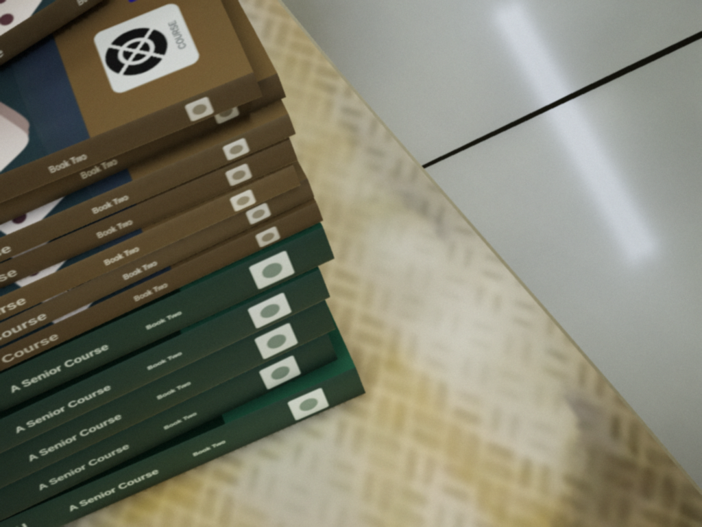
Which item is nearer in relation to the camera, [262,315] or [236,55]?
[236,55]

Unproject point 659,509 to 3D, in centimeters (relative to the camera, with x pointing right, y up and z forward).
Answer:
(10.5, -8.3, 63.7)

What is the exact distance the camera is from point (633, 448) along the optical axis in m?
0.65

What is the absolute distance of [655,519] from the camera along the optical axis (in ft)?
2.09

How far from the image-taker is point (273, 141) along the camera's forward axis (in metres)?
0.57

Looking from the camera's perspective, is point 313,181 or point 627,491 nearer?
point 627,491

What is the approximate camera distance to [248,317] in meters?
0.63

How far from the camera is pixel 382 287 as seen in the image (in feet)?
2.32

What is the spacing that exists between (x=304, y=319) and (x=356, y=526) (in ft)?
0.25

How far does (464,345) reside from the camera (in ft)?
2.25

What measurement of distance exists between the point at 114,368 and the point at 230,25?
0.422ft

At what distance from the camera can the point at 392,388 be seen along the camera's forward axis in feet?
2.24

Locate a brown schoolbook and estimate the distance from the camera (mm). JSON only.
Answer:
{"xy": [55, 274], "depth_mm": 576}

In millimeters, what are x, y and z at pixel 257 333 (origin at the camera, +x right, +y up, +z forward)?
(-32, -24, 636)

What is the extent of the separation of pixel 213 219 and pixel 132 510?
14.1 centimetres

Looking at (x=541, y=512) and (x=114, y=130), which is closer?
(x=114, y=130)

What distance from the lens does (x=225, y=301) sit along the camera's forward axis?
61.6 cm

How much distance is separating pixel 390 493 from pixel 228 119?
0.17 meters
